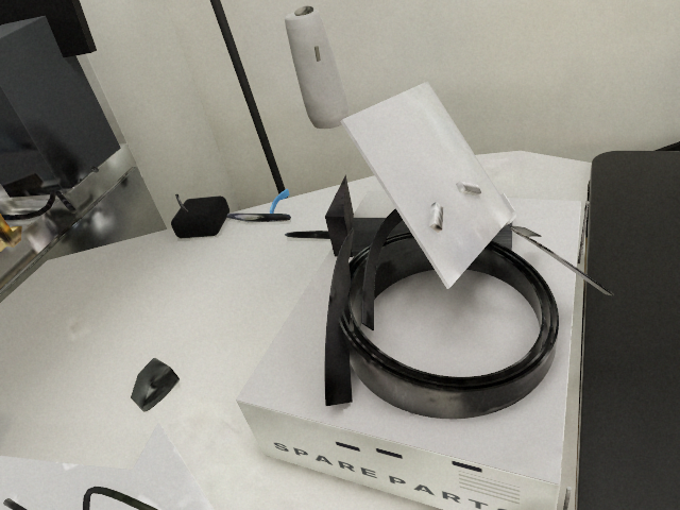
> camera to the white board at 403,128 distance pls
56.6 centimetres.
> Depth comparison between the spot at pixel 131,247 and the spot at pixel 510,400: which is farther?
The spot at pixel 131,247.
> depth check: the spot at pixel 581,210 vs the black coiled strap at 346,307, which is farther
The spot at pixel 581,210.
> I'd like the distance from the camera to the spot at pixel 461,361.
51.4 centimetres.
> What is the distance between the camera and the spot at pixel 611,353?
59.1 centimetres.
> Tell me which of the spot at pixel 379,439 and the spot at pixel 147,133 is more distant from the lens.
The spot at pixel 147,133.
